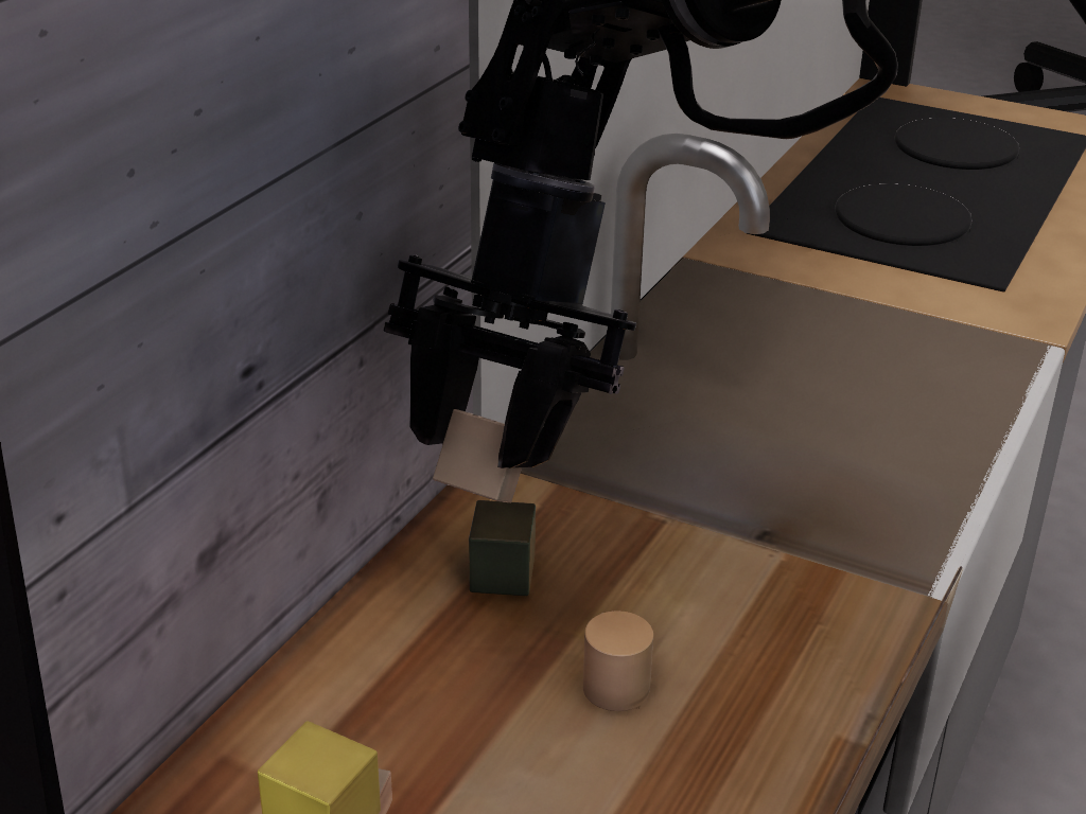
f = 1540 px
(1) Measure longest side of the beige cylinder at (612, 679). (in metres) Tell me briefly.
Solution: It's about 0.041 metres long.
(2) What does the beige cylinder at (612, 679) measure across? (in metres) Tell me briefly.
Solution: About 0.028 metres across.
(3) In this picture, how far from the camera is the green block at (497, 533)? (in metres) Tell me briefly.
Solution: I'd say 0.679 metres.
